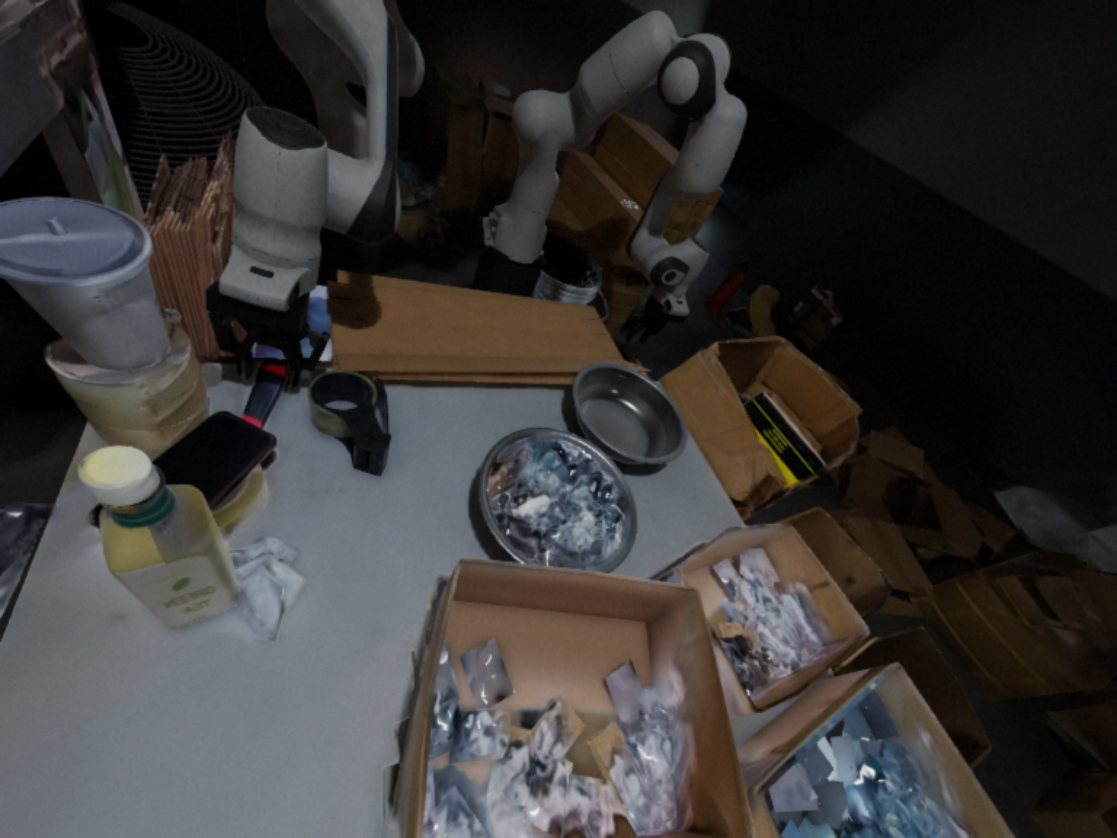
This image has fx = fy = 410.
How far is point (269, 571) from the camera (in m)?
0.465
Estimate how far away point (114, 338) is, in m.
0.401
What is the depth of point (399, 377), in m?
0.701
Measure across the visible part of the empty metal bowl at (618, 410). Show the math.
True size ≈ 25.1 cm
Opposite edges: (576, 376), (679, 455)
Size in pixels = √((679 − 576)² + (455 − 376)²) = 130 px
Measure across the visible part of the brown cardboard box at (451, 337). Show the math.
True size ≈ 66.5 cm
Opposite edges: (331, 325), (620, 355)
Size in pixels = √((620 − 331)² + (355 − 325)²) = 291 px
